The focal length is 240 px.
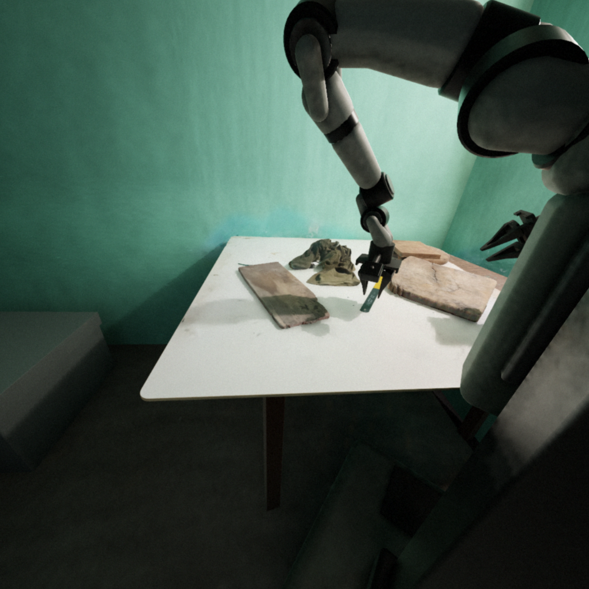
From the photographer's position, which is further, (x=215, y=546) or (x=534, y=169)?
(x=534, y=169)

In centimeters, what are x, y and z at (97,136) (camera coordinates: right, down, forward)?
(-80.2, -64.5, 97.9)

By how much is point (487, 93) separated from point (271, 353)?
0.453 m

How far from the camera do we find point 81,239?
3.822 ft

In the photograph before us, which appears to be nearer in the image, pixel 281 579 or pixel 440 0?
pixel 440 0

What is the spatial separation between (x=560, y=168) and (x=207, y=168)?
1.134 meters

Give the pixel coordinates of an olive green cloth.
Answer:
[338,264]

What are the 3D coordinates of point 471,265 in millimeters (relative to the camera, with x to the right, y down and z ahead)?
(736, -121, 1002)

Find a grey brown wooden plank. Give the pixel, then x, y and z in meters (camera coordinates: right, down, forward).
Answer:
(266, 283), at (-0.084, -0.034, 0.714)

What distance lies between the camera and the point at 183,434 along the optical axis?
1.016 meters

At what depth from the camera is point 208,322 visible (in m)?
0.551

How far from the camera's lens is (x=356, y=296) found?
2.290 feet

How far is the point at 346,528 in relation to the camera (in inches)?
24.91

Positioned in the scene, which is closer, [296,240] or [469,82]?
[469,82]

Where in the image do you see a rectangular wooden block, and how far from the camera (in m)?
(423, 252), 0.969 m

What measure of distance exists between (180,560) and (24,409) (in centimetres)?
72.1

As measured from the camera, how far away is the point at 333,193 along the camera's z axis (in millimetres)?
1150

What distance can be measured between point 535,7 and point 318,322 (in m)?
1.414

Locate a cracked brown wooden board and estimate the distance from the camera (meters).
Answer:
(424, 274), 0.791 meters

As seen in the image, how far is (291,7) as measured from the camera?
0.845 m

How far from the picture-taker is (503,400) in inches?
12.27
